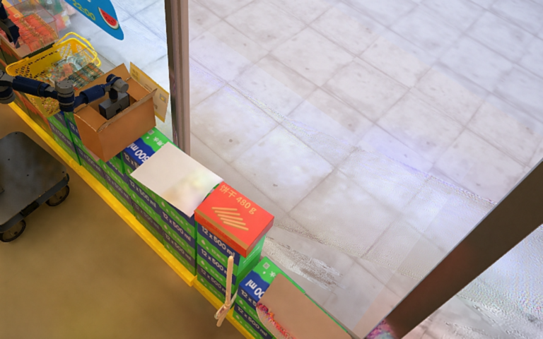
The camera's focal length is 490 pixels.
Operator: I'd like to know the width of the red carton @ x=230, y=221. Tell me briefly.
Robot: That'd be about 0.33 m.
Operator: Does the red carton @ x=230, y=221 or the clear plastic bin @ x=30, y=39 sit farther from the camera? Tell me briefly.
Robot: The clear plastic bin is the more distant one.
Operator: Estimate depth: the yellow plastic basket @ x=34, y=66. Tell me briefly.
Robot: Roughly 2.93 m.
